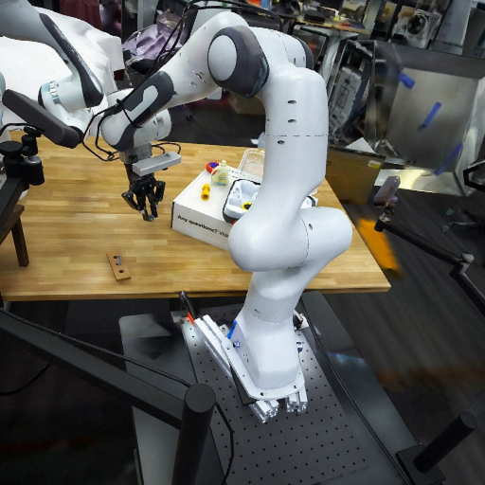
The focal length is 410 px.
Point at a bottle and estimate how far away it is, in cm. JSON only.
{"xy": [222, 178], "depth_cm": 138.6}
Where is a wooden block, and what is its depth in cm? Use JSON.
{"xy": [121, 267], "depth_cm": 116.3}
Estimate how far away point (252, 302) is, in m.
0.857
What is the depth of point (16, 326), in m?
0.522
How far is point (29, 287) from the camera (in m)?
1.078
